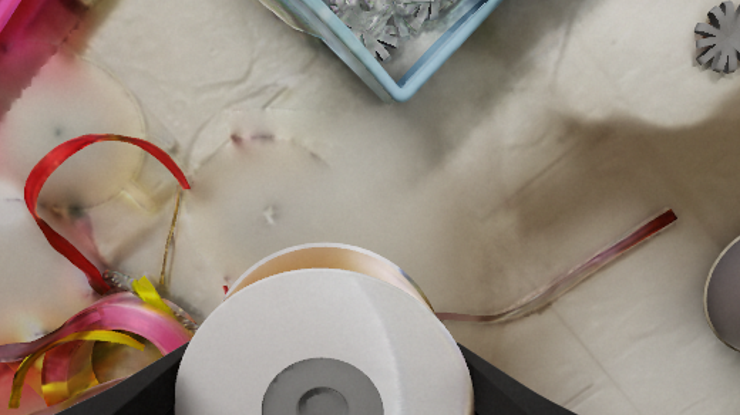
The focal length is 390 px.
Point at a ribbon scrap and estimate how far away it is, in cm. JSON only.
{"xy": [575, 277], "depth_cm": 18.7}
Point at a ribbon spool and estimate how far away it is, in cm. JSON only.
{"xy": [727, 313], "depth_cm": 17.8}
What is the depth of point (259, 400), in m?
0.090
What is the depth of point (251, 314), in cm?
8.7
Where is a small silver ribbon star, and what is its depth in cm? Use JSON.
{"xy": [729, 31], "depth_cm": 16.7}
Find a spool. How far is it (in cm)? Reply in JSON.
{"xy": [305, 361], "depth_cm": 8.9}
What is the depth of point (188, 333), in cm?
18.4
